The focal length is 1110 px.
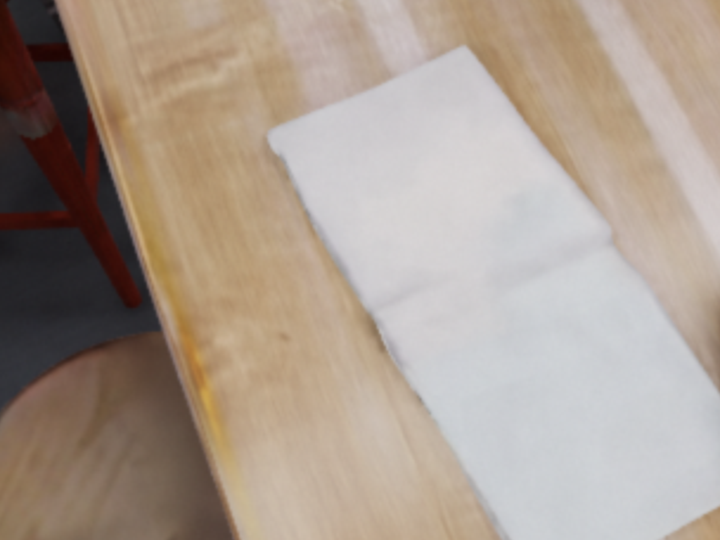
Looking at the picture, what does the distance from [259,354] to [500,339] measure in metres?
0.133

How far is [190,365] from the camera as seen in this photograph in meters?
0.600

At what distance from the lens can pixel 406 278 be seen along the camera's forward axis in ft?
2.046

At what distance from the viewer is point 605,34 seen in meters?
0.707

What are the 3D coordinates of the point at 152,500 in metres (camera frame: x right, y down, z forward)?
(-0.166, 0.186, 0.878)

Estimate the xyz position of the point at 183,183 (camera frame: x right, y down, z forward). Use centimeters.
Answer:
(-10.3, -5.0, 64.9)

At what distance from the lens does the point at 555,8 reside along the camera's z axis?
715mm

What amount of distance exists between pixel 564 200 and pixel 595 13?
0.142 metres

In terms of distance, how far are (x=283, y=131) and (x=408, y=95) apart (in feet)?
0.262

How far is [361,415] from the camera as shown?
59.1 centimetres

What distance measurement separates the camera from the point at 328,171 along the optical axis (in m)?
0.650

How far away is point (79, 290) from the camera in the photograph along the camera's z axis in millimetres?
1670

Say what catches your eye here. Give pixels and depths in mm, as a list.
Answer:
- white paper napkin (503, 254): 633 mm

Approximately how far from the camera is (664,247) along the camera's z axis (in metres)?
0.642
